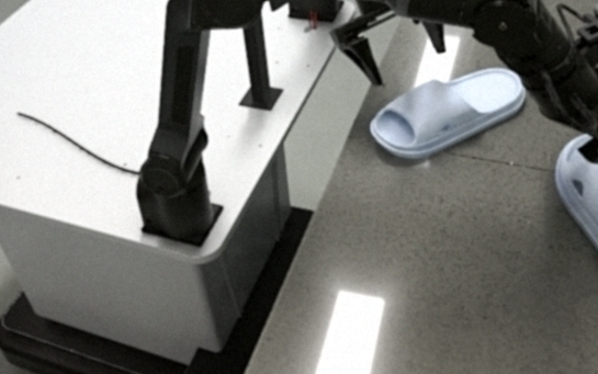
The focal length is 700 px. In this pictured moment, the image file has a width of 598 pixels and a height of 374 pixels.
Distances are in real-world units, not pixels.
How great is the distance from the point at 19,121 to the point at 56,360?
0.65 metres

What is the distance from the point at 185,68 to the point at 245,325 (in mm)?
805

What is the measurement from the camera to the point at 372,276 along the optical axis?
0.77 meters

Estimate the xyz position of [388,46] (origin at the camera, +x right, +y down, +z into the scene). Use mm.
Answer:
(139, -218, 1074)

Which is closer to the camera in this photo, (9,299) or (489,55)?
(489,55)

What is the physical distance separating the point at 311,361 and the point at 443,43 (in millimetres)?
437

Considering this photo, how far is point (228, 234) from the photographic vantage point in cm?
96.4

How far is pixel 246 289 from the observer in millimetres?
1473

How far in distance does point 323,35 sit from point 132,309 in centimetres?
66.6

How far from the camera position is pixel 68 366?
1.56 m

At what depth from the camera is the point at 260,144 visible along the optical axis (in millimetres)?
1084

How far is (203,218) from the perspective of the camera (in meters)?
0.94

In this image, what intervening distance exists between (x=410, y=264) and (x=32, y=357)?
113.2cm

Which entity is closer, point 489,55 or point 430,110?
point 430,110

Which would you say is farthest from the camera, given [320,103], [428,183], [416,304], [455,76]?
[320,103]

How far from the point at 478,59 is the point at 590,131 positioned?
1.447 feet

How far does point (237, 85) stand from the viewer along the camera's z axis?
1197 mm

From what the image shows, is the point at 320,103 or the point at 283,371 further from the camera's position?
the point at 320,103

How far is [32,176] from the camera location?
3.496ft

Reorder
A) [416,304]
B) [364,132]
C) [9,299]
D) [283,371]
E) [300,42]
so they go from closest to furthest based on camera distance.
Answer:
[283,371] → [416,304] → [364,132] → [300,42] → [9,299]

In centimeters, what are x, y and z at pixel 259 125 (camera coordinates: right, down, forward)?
(-6.4, -10.0, 111.6)

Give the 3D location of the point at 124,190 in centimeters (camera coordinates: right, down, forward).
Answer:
(-26.1, 0.5, 103.0)

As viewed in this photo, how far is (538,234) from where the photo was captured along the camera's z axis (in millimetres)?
796
